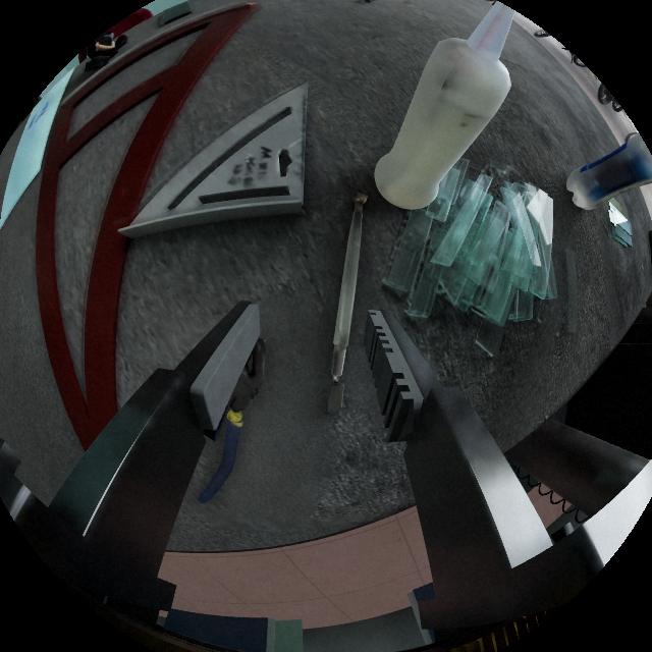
What is the range offset of the spot at pixel x=88, y=404 behind the cream squeeze glue bottle located at x=454, y=105? In cm, please. Reply in plain English.

Close to 10.4 centimetres.

Tell me if the grey speed square located at x=257, y=173 is farther away than the spot at pixel x=417, y=487. True or false?

True.

what depth is the spot at pixel x=403, y=159 at
In cm, please. Reply in plain English.

I'd estimate 14.4 centimetres.

What depth would a depth sensor at the camera report for the white water bottle located at x=584, y=201? In cm, please. Reply in plain English.

Roughly 18.6 centimetres.

What's the camera depth reading for the blue handled pliers located at x=248, y=393? In cm, please. Reply in plain English.

18.2 centimetres or so.

How far does the camera sit from the glass cutter located at x=344, y=316? In cm, please. Reply in plain English.

Approximately 18.8 centimetres.

Depth to the glass strip located at x=464, y=221, please. In cm, please. Reply in plain English.

18.3 centimetres.

Please report the distance between the lens and the spot at pixel x=104, y=399. In cm, please. Reply in plain English.

Around 18.5 centimetres.

